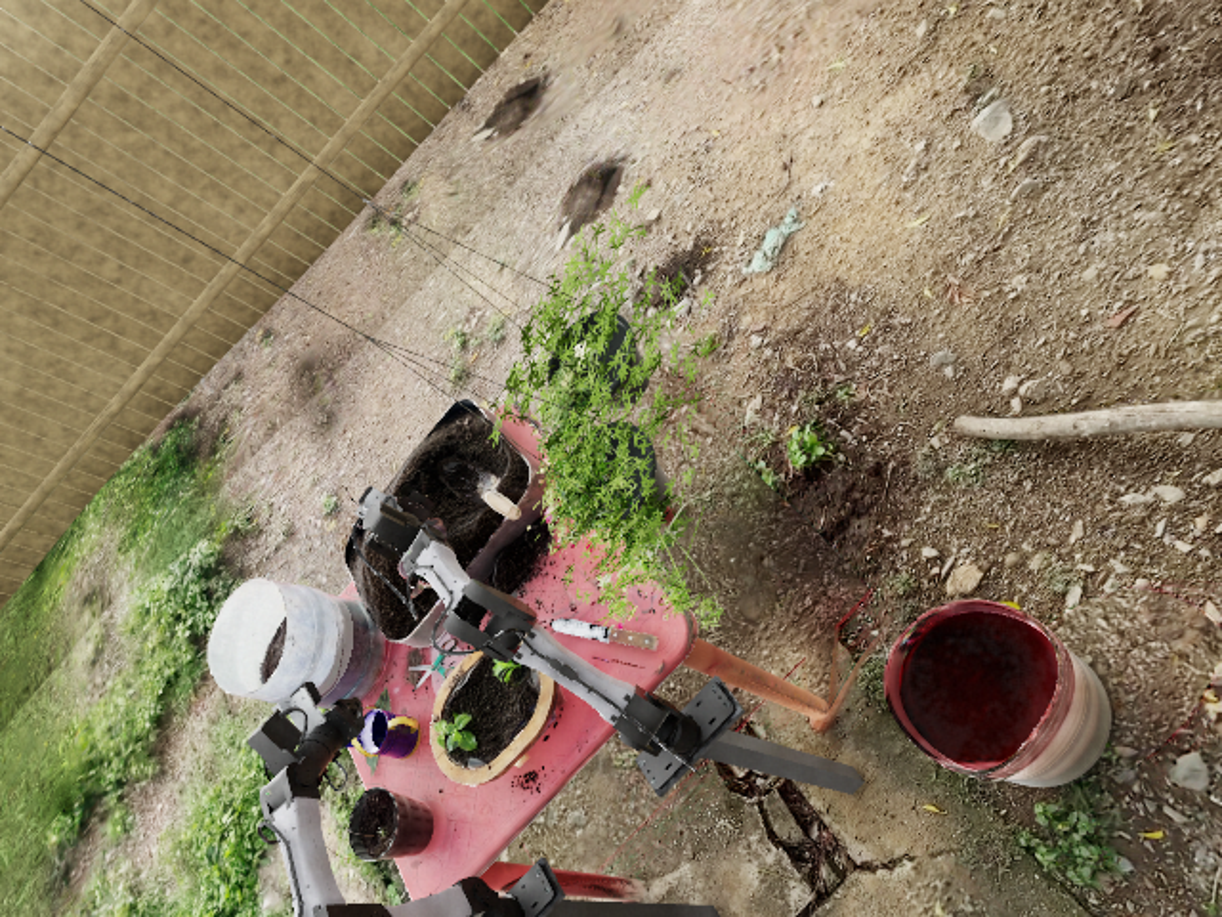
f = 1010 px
The real width of the bucket @ (972, 719) is roughly thirty centimetres.
From the lens, the long wooden stick is about two hundred twenty-six centimetres away.
The span of the black flower pot @ (373, 820) from edge to edge is sixteen centimetres.
In this image, the depth of the black flower pot @ (373, 820) is roughly one hundred ninety-five centimetres.
The picture puts the kitchen knife at a depth of one hundred eighty-one centimetres.
